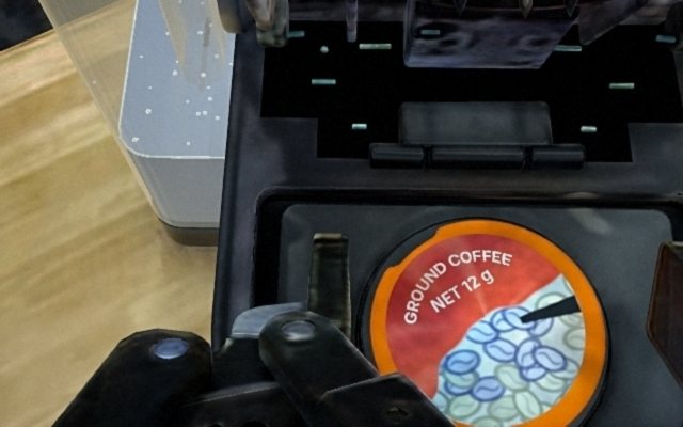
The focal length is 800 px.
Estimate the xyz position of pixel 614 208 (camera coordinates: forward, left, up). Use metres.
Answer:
(0.189, -0.064, 0.001)

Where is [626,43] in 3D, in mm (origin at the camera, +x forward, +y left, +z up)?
(206, -73, 44)

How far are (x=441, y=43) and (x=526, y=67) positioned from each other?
0.092 feet

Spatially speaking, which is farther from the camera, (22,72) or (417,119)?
(22,72)

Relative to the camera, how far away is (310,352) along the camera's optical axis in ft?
0.37

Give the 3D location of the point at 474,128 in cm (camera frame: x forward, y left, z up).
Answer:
(19.2, -3.2, 2.0)

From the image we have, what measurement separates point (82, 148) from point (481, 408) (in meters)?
0.39

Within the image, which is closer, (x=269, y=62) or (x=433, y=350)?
(x=433, y=350)

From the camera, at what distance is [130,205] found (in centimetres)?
48.3

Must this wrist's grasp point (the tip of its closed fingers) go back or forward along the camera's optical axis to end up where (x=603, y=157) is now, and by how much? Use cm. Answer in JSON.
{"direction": "forward", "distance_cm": 2.2}

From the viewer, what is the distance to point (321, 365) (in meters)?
0.11

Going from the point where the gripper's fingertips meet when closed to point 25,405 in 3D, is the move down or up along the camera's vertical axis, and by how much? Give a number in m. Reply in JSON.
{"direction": "down", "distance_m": 0.092}

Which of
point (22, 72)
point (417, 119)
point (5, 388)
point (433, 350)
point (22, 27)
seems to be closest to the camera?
point (433, 350)

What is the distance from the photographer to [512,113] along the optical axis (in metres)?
0.19

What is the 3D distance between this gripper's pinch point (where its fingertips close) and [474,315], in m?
0.01

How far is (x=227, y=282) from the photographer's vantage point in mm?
181

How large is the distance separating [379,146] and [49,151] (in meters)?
0.36

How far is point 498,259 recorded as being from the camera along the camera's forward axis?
18.0 centimetres

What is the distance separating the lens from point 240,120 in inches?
7.78

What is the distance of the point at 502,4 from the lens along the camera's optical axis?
6.22 inches

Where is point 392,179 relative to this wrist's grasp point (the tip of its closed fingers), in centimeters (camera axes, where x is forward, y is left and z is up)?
(2.0, 2.1, 2.0)

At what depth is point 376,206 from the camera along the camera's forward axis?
7.46 inches

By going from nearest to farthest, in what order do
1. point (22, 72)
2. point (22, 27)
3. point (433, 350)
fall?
1. point (433, 350)
2. point (22, 72)
3. point (22, 27)

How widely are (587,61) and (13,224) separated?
37.9 cm

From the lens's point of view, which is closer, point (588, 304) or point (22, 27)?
point (588, 304)

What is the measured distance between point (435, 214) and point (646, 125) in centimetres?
5.7
